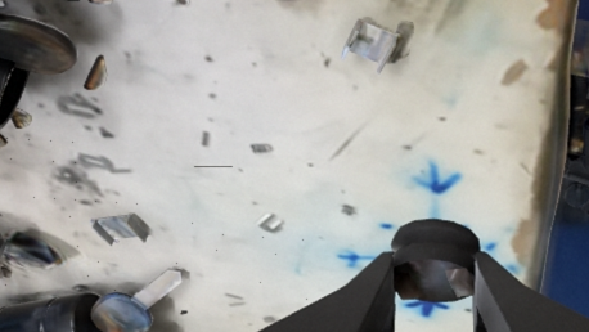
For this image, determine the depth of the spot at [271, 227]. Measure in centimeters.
27.8
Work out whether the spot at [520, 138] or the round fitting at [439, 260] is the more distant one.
spot at [520, 138]
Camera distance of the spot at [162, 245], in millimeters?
299
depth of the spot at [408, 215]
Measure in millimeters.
259
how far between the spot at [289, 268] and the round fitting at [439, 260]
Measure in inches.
5.4
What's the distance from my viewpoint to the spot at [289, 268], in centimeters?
29.6
